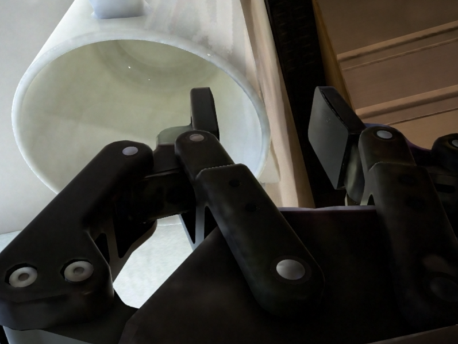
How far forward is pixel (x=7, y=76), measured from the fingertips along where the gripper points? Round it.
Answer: ~10 cm
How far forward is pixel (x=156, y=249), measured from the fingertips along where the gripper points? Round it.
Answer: ~8 cm
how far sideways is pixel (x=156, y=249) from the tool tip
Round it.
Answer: left 5 cm
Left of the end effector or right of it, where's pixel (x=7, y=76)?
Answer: left
